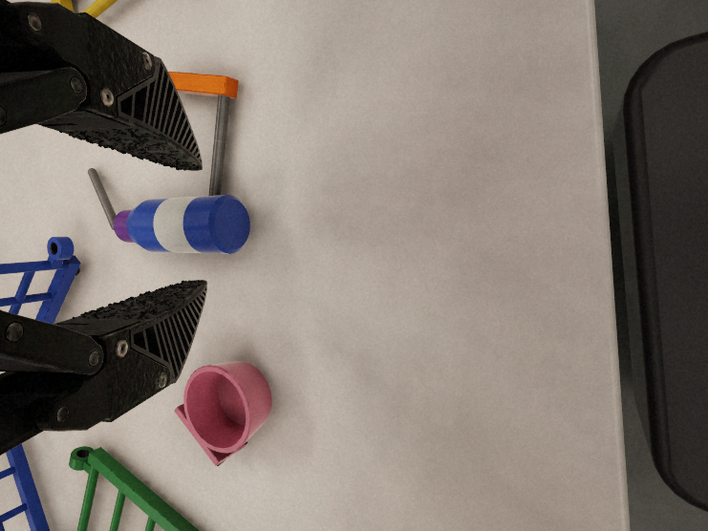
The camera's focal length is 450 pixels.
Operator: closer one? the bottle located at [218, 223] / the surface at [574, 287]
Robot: The surface at [574, 287] is closer to the camera.
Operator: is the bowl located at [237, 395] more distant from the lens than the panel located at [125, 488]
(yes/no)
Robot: no
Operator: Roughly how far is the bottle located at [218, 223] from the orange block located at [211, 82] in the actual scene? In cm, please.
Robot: It's about 7.1 centimeters.
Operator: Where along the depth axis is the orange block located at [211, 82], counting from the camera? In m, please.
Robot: 0.217 meters or so.
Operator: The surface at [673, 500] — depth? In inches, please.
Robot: The camera is 32.6 inches from the surface at [673, 500].
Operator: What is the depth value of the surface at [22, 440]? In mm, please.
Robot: Maybe 100 millimeters.
